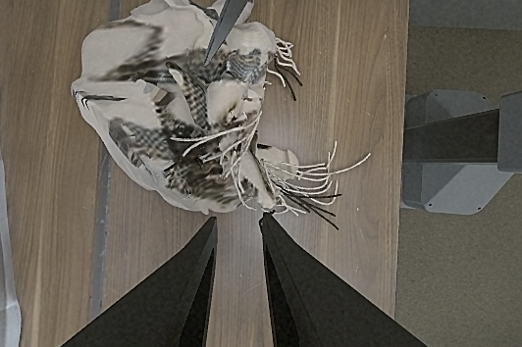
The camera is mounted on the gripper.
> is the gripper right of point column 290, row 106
no
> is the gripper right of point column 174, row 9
yes
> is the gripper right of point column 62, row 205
yes
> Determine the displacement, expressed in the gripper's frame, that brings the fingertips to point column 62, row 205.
left by 286 mm, then down by 145 mm, then forward by 189 mm
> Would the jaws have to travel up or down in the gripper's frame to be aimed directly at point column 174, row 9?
up
